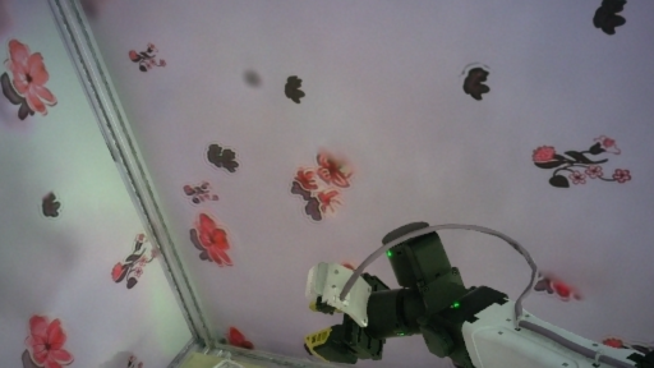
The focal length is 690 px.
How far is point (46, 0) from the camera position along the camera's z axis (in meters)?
1.04

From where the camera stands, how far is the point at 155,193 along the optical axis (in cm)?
121.9

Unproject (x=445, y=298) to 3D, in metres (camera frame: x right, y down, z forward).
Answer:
(0.129, 0.125, 0.754)

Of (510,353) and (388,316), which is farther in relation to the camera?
(388,316)

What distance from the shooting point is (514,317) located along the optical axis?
657mm

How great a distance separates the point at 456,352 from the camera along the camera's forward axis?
712mm

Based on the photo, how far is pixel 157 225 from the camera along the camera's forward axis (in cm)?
122.9

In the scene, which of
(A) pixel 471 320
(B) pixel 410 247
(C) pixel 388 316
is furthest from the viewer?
(C) pixel 388 316

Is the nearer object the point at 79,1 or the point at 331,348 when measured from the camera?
the point at 331,348

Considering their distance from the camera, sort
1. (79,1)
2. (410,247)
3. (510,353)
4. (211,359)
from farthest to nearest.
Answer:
(211,359) > (79,1) > (410,247) > (510,353)

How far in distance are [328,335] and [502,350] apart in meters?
0.25

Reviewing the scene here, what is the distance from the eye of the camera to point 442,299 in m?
0.75

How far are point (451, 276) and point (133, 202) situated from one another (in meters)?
0.67

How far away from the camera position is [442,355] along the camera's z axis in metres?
0.71

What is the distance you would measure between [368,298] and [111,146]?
56.9cm

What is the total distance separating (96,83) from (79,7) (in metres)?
0.12

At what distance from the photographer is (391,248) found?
763mm

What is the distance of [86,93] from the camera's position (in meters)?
1.12

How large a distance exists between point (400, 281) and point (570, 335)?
219mm

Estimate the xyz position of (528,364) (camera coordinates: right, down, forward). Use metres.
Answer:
(0.177, 0.159, 0.608)

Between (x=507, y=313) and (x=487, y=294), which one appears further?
(x=487, y=294)

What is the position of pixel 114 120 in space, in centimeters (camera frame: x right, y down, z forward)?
(-34.8, -10.3, 112.7)

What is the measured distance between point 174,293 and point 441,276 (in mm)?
713
